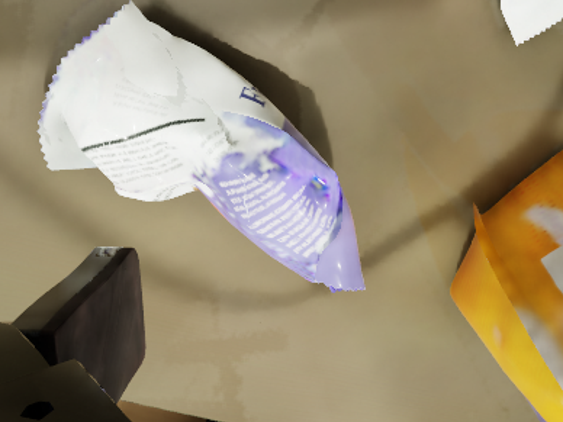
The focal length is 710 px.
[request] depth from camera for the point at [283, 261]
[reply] 22.3 cm.
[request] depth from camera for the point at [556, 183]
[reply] 26.0 cm.
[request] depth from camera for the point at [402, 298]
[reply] 30.0 cm.
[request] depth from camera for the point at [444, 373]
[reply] 33.4 cm.
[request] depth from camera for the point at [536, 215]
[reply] 25.7 cm.
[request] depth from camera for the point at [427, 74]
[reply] 23.9 cm.
